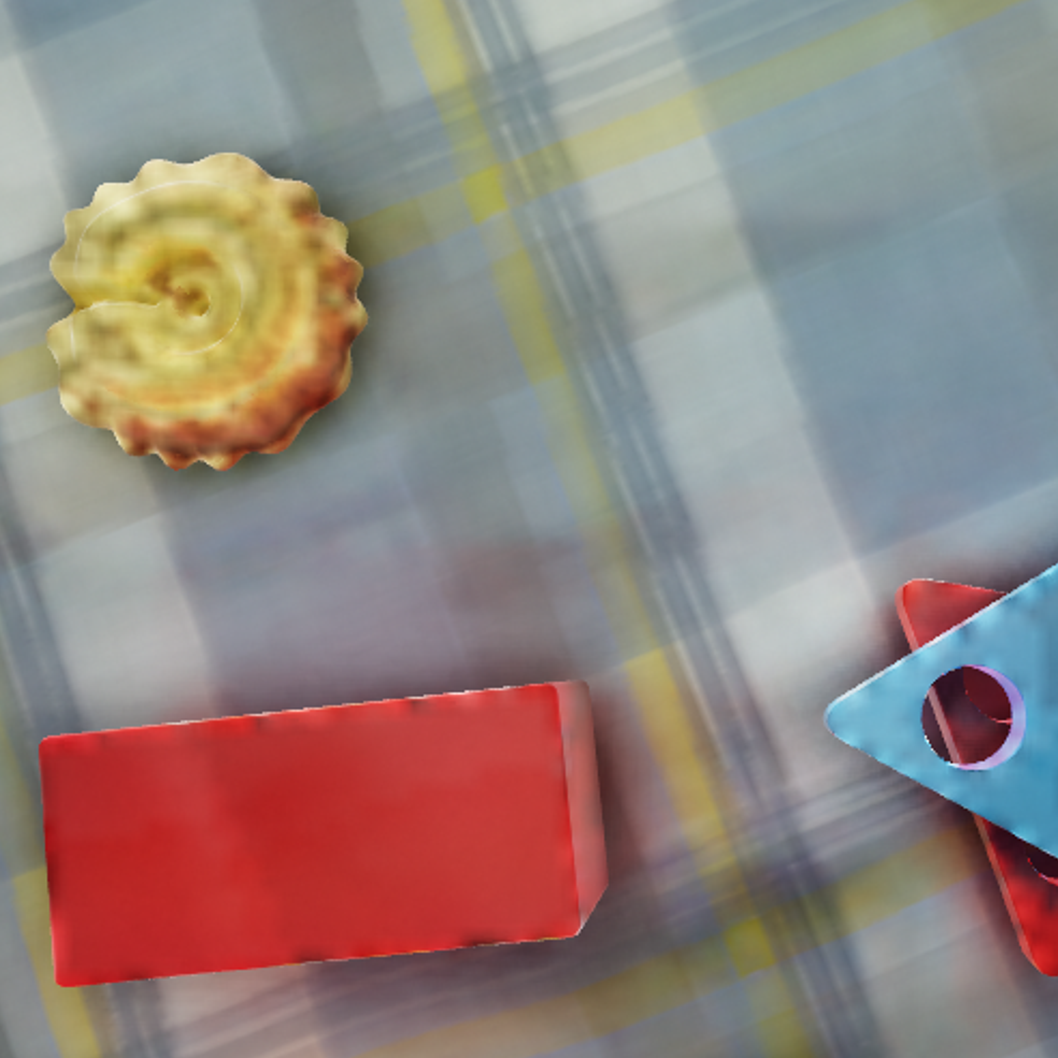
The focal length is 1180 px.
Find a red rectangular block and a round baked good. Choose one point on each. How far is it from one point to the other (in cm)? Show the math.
Red rectangular block: pixel (168, 837), depth: about 13.2 cm
Round baked good: pixel (216, 263), depth: about 15.8 cm
Gap across the image: about 7.2 cm
Depth gap = 15.8 - 13.2 = 2.6 cm
Straight-line distance = sqrt(gap across the image^2 + depth gap^2) = sqrt(7.2^2 + 2.6^2) = 7.7 cm
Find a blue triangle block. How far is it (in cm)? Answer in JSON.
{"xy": [1046, 652], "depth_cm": 14.1}
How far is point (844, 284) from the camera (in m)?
0.162
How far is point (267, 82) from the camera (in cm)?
16.6
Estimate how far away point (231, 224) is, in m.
0.155
